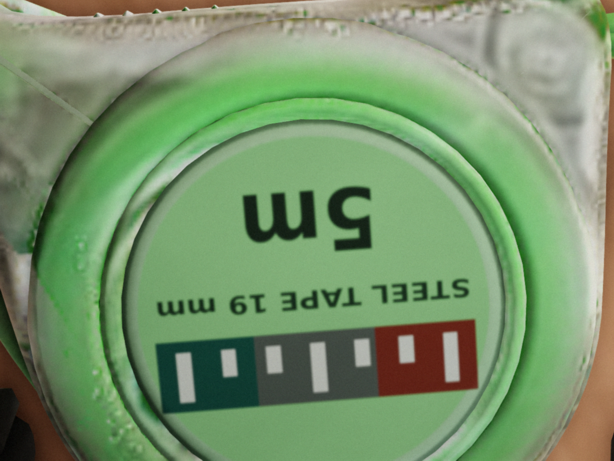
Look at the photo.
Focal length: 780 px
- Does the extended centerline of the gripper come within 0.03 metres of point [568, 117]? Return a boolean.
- false
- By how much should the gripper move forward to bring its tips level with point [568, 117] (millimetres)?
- Looks like 6 millimetres.
